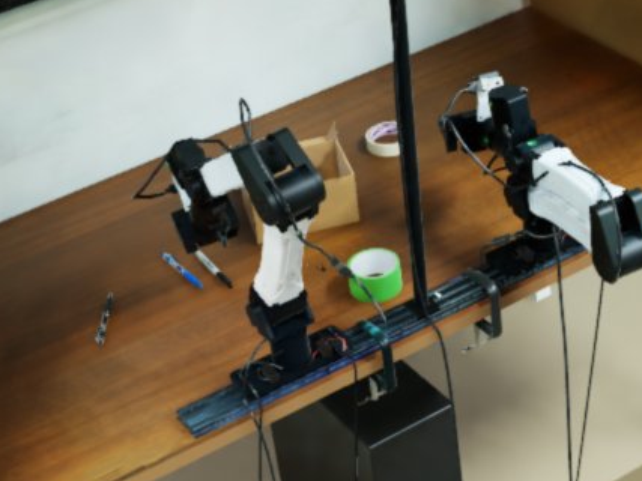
### Is the white tape roll at pixel (393,149) in excess of 800 cm from the lens? (yes/no)
no

### distance from camera to point (86,116) (cm)?
312 cm

### Report the point-to-point distance between point (532,197) and the white tape roll at pixel (393,149). Answer in cm.
50 cm

### I'm trying to figure out how much farther back point (490,12) is than point (462,323). Any idea (cm)?
82 cm

### need distance point (493,86) to point (490,12)
Answer in cm.
77 cm

### Can you tell how far point (20,379) is from the camera (cm)?
271 cm

### Please estimate how far point (462,323) lies from point (20,379). Answer in cm.
74 cm

### Checking: how far is point (532,197) from my camera right now (cm)?
270 cm

